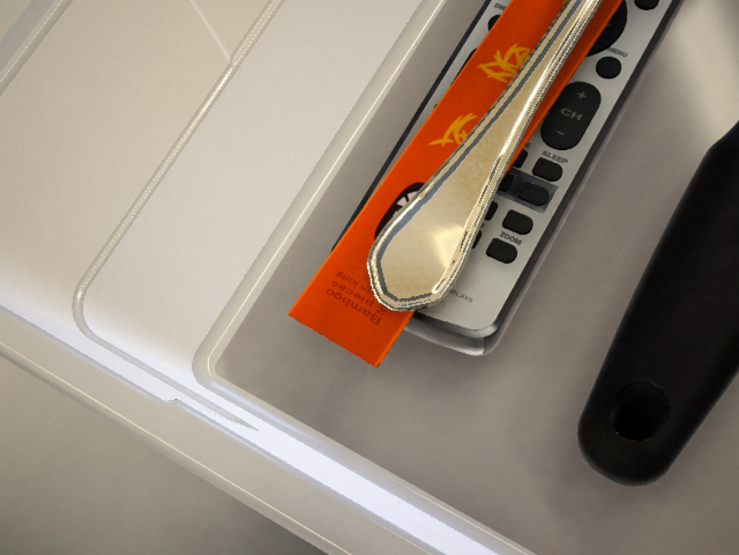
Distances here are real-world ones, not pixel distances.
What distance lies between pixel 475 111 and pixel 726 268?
0.246 feet

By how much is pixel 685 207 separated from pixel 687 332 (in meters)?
0.035

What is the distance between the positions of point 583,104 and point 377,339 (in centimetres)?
8.6

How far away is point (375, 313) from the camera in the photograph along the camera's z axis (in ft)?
0.822

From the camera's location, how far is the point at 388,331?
0.820 ft

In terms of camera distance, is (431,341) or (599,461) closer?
(599,461)

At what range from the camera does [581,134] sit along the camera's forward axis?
0.883 feet

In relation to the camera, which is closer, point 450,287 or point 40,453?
point 450,287

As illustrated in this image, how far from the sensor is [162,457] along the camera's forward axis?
0.276 metres

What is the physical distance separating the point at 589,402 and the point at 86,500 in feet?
0.443

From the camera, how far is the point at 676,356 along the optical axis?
0.242m

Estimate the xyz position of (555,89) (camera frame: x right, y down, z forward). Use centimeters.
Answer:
(5.0, -5.0, 27.2)

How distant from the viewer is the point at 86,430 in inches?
11.06

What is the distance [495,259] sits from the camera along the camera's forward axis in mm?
259

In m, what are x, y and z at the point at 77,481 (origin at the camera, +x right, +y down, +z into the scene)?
(-0.079, 0.055, 0.276)

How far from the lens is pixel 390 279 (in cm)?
25.1
